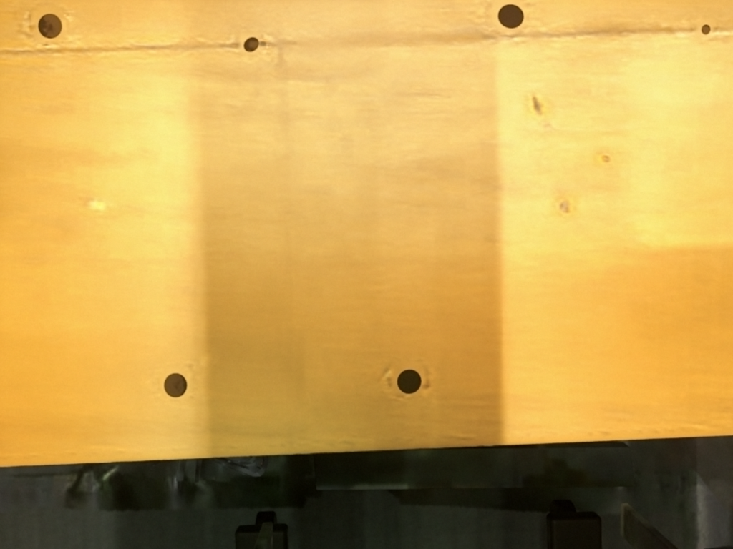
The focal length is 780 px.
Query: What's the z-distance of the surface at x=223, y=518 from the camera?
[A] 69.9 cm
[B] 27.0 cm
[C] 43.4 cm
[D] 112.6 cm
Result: D
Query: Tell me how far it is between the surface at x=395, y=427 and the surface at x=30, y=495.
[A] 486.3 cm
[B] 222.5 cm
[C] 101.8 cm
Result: C
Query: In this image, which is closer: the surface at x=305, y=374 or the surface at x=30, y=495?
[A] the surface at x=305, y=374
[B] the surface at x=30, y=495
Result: A
